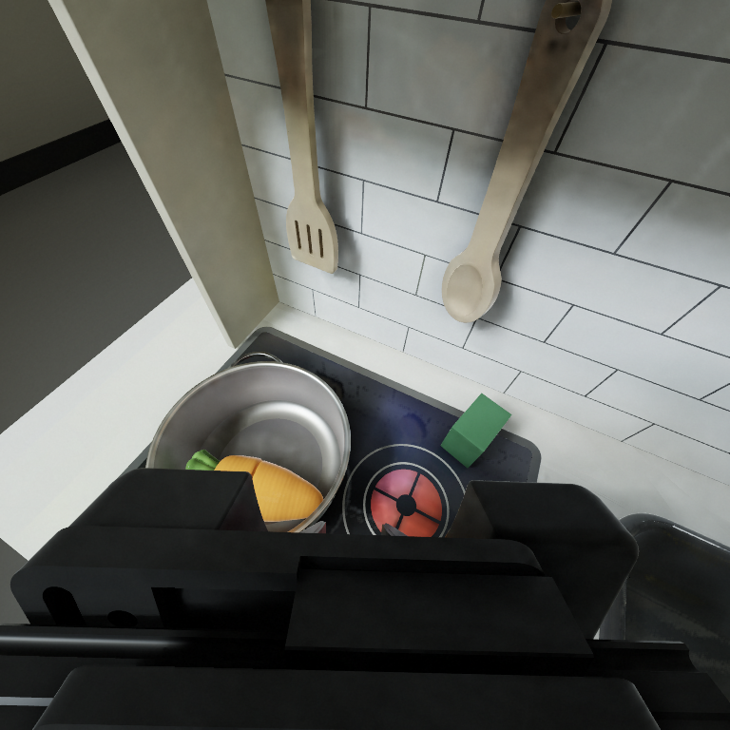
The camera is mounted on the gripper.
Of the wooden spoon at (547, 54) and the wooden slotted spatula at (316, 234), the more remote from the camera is the wooden slotted spatula.
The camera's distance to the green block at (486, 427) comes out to twenty-three centimetres.
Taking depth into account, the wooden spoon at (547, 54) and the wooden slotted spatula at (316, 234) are fifteen centimetres apart.
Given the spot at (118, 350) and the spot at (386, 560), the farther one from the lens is the spot at (118, 350).
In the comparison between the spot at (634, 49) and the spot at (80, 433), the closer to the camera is the spot at (634, 49).
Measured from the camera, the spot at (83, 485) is twenty-four centimetres away.
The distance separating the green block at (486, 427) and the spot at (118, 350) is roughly thirty-three centimetres.
